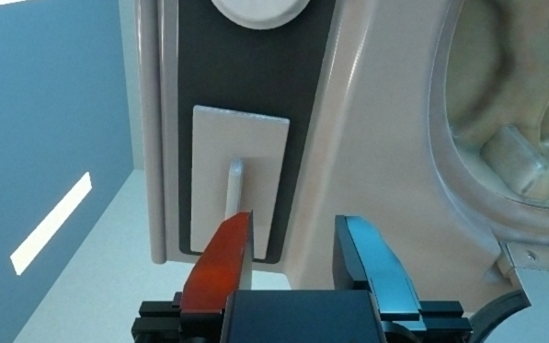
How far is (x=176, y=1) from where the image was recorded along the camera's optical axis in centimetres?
15.9

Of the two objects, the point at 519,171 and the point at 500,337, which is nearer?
the point at 500,337

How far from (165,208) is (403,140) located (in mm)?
149

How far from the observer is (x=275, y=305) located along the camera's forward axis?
62 millimetres

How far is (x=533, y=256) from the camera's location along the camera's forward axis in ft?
0.707

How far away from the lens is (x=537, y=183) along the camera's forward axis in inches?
9.59

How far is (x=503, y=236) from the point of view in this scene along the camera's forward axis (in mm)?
230

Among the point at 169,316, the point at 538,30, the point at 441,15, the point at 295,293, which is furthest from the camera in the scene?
the point at 538,30

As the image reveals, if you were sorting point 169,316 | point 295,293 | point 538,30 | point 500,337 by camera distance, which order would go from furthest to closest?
point 538,30 > point 500,337 > point 169,316 > point 295,293

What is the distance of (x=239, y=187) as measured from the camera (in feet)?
0.611

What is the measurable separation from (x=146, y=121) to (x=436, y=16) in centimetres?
14.7

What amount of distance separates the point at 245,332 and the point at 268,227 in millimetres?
160

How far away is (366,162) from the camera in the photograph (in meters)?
0.179

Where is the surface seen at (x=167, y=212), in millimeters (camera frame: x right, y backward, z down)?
(-68, -222, 27)

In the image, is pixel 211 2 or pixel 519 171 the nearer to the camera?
pixel 211 2

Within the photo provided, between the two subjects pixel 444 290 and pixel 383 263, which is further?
pixel 444 290

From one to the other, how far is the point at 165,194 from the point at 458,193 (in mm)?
187

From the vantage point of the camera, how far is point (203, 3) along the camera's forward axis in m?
0.156

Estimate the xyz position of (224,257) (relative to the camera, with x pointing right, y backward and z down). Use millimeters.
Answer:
(-16, -111, 28)

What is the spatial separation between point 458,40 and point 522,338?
21.1 cm

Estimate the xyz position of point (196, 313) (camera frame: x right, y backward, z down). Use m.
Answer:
(-0.021, -0.094, 0.039)

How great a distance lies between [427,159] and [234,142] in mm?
101

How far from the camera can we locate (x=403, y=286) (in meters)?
0.100
